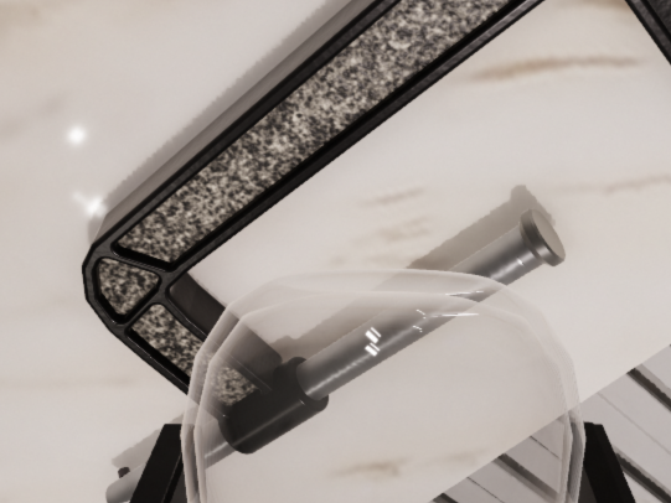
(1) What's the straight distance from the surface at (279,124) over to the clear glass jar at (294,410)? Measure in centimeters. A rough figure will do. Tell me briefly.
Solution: The distance is about 22 cm.
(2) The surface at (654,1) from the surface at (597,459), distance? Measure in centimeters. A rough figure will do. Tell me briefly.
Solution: Straight line: 20 cm.
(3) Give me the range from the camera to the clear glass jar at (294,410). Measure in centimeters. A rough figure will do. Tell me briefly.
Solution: The clear glass jar at (294,410) sits about 15 cm away.
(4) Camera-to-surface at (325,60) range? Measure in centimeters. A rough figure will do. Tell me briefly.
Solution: The depth is 34 cm.
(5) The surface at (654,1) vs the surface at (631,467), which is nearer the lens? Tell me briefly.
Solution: Going with the surface at (654,1).
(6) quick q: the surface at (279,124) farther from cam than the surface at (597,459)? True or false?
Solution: True
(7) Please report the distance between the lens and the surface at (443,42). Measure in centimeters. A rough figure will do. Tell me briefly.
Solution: It's 33 cm away.
